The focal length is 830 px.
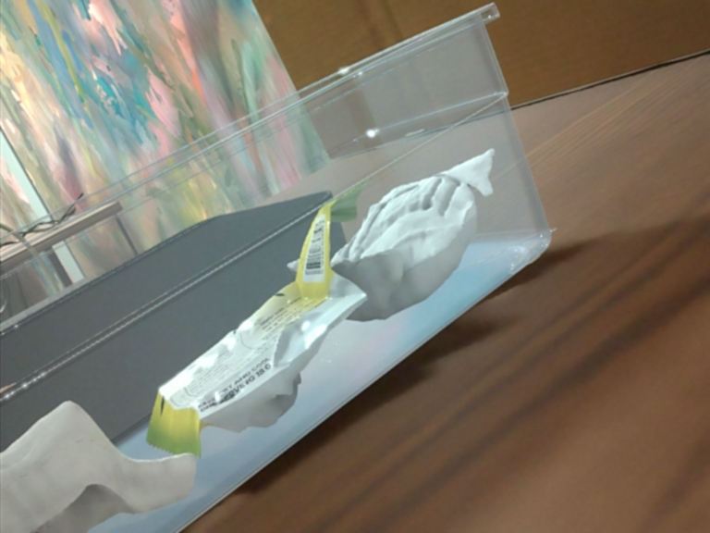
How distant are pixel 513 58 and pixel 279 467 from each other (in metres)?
0.526

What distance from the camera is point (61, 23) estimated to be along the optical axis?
177.4 centimetres

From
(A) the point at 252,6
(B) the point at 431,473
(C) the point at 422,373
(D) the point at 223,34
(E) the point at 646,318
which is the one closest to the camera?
(B) the point at 431,473

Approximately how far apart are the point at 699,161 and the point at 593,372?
0.177 metres

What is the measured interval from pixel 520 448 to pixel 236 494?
99 mm

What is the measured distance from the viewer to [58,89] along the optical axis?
201.8cm

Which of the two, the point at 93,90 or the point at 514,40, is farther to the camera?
the point at 93,90

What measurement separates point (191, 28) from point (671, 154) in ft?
3.452

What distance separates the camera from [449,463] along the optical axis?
0.226 metres

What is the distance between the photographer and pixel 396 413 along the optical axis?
269 mm

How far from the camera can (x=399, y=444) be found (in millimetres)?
248

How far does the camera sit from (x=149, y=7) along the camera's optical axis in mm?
1396

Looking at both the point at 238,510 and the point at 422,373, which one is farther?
the point at 422,373

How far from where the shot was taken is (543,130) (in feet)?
1.951

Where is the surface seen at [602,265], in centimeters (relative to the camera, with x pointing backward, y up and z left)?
(-30.8, 0.1, -9.2)

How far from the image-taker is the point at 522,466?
0.208 meters

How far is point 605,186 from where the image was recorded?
39.9 centimetres

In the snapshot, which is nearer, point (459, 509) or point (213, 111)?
point (459, 509)

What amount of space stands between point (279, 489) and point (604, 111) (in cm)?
40.0

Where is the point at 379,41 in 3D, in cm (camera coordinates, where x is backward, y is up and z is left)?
(-81.6, 22.2, -2.4)

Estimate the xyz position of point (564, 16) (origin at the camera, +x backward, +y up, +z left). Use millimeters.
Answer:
(-651, 197, -165)

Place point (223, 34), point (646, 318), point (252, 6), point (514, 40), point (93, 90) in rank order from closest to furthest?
point (646, 318) < point (514, 40) < point (252, 6) < point (223, 34) < point (93, 90)

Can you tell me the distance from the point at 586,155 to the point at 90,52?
147.9 cm
